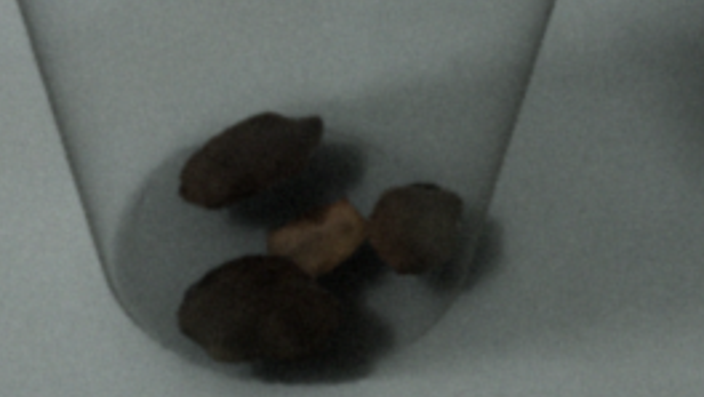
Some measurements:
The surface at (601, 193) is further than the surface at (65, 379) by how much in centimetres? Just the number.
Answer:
4.0
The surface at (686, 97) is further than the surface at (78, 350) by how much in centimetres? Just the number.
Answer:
5.8
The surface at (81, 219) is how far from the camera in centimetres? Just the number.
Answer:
21.7
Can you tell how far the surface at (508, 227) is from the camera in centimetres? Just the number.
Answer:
22.1
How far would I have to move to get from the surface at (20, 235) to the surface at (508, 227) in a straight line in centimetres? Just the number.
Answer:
9.9
